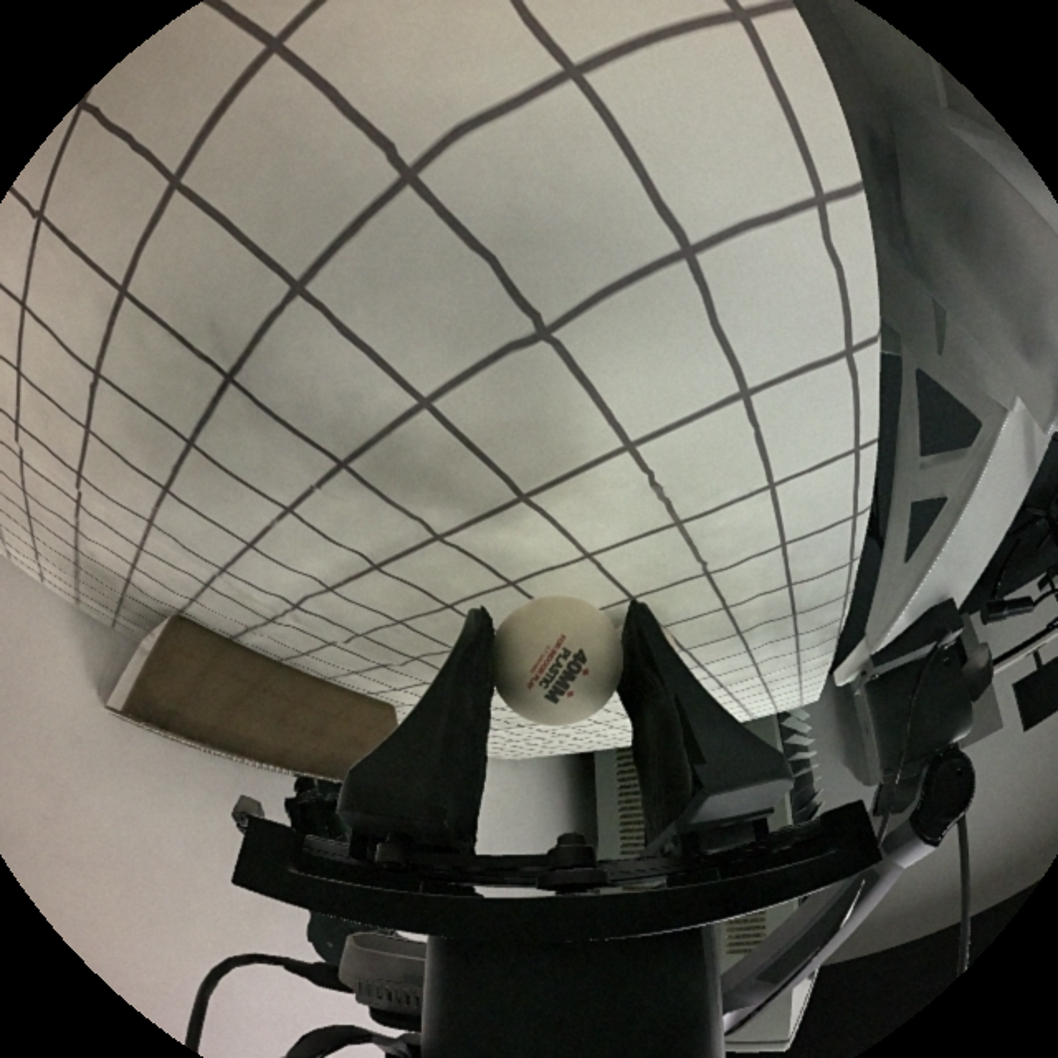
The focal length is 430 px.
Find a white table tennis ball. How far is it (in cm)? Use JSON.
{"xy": [559, 648], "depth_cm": 10.7}
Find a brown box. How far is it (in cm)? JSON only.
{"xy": [207, 680], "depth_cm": 23.3}
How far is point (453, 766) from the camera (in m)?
0.07
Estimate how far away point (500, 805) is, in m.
0.72
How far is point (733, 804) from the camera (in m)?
0.07
